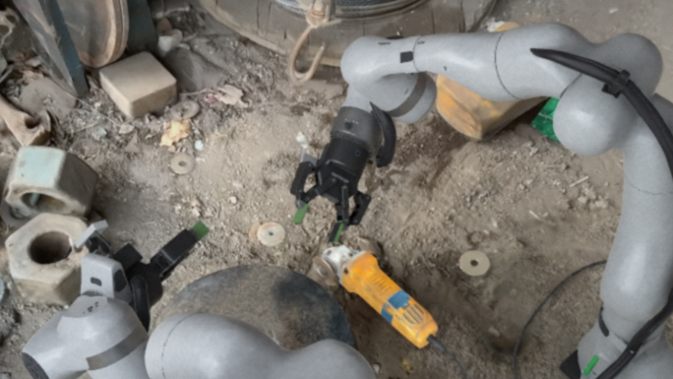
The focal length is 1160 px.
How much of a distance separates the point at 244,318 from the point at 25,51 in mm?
846

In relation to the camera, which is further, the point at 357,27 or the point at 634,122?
the point at 357,27

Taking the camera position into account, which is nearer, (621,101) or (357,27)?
(621,101)

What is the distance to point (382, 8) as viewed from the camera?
2.630 m

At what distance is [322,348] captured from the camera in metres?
1.337

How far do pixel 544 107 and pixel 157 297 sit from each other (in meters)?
1.121

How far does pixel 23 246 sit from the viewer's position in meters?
2.191

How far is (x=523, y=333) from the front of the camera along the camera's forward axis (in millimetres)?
2196

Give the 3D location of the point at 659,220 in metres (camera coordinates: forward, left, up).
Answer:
(1.757, -0.492, -0.046)

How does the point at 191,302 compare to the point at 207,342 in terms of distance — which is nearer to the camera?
the point at 207,342

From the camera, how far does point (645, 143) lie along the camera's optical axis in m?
1.677

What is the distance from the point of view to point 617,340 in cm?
200.2

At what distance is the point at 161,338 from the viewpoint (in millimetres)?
1383

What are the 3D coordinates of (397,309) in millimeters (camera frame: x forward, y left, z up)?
(2159, -113, -224)

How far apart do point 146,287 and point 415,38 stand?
57.8cm

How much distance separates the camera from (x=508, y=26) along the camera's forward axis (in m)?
2.533

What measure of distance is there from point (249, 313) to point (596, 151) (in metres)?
0.750
